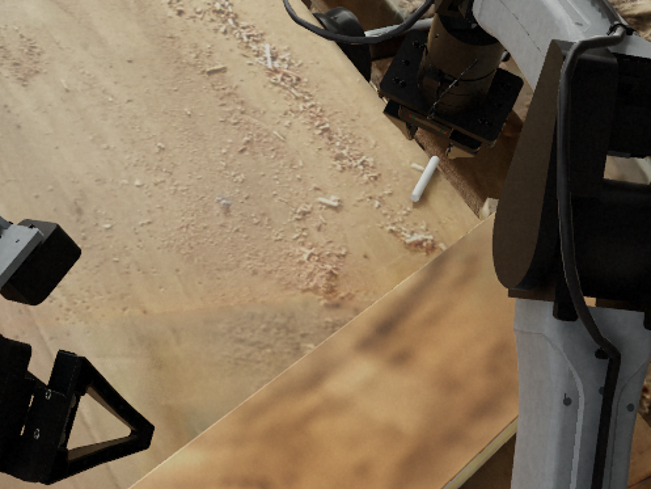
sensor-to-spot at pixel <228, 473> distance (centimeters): 73.7
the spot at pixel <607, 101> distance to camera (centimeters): 55.0
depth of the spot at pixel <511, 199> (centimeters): 59.0
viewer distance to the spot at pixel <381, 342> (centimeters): 83.9
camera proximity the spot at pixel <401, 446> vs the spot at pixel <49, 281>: spot at pixel <49, 281>
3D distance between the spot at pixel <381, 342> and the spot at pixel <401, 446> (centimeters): 8.7
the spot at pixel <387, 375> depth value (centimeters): 82.0
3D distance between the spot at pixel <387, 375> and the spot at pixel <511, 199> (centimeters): 26.3
